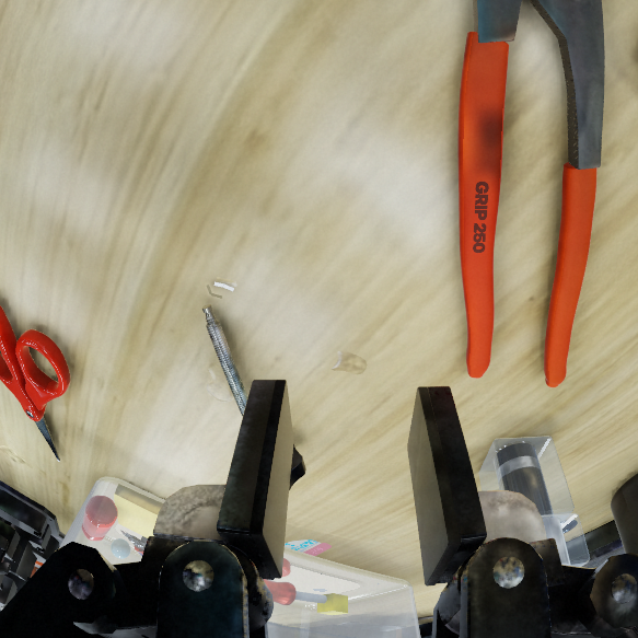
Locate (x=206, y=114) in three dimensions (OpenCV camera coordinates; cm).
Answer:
(-3.7, -6.5, 11.0)

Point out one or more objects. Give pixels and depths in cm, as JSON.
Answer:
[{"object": "red scissors", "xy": [32, 389], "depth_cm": 18.9}]

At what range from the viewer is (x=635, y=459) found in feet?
0.65

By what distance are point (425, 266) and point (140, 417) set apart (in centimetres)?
17.7

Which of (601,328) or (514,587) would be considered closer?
(514,587)

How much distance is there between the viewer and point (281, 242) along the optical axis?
0.14 meters

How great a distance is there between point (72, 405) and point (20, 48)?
20.1 centimetres

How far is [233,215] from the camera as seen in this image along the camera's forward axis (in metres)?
0.13

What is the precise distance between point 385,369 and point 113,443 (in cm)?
19.2

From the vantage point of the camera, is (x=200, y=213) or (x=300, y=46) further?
(x=200, y=213)

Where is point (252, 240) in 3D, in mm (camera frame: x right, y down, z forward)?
(-24, -28, 136)

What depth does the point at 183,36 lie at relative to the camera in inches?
3.73

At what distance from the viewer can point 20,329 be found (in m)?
0.18

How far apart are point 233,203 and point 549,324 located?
0.412ft

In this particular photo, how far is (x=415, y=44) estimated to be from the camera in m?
0.09

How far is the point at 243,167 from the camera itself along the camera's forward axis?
0.12m

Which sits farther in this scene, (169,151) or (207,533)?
(169,151)

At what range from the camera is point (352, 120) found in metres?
0.11
